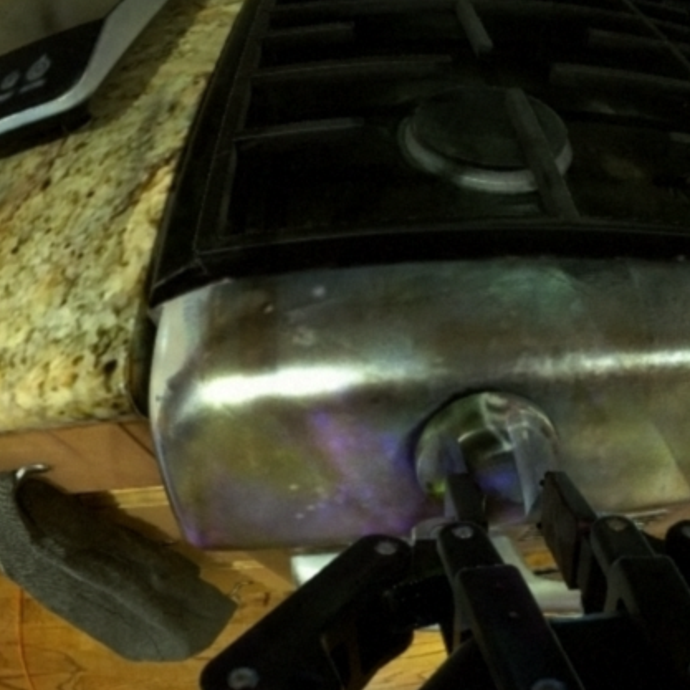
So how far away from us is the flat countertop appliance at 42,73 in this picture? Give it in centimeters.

roughly 27.9 cm

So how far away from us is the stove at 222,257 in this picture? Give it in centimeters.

roughly 19.6 cm

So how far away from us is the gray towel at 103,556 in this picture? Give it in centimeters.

roughly 39.8 cm

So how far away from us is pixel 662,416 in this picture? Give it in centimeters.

roughly 17.1 cm

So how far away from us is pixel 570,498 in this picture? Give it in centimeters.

roughly 13.2 cm

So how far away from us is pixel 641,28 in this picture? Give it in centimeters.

roughly 31.0 cm

